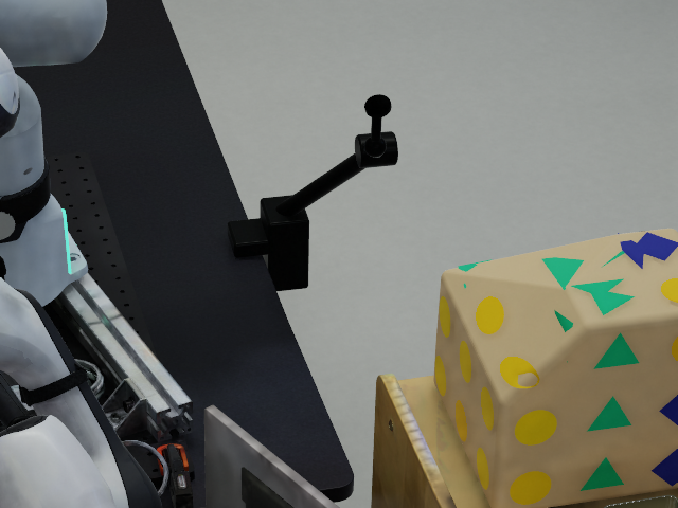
Q: Need the closer of point (263,506) and point (198,165) to the camera.
A: point (263,506)
Q: Work out how much farther point (84,108) lies from the camera than point (64,229) does.
A: 0.44 m
Q: Depth of point (172,269) from the viewer?
A: 2.73 m
Q: What distance is point (334,174) from the camera at?
A: 2.64 m
Q: What is the distance between point (198,165) and point (84,108), measured point to point?
A: 0.19 m
Q: Estimate the distance from the camera to point (203,288).
A: 2.70 m
Q: Distance between point (203,288) and point (334,174) please
A: 0.20 m
